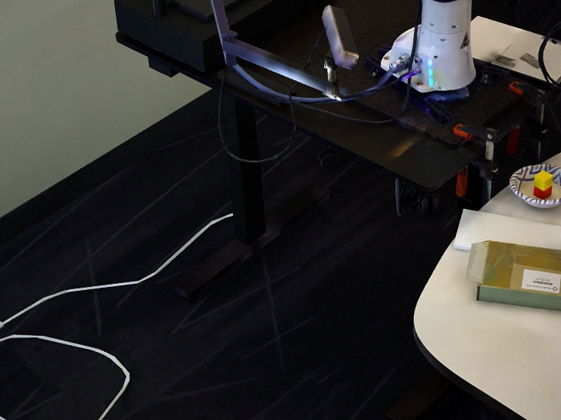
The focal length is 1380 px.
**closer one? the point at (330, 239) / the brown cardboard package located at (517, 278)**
the brown cardboard package located at (517, 278)

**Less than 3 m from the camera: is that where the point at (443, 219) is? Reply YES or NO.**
NO

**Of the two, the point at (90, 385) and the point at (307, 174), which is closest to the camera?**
the point at (90, 385)

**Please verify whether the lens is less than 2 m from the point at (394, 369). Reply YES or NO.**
NO

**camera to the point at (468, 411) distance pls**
3.65 m

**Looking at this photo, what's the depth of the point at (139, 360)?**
3.84 m

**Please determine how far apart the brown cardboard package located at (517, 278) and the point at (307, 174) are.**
1.68 m

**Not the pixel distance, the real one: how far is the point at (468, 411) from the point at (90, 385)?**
1.03 m

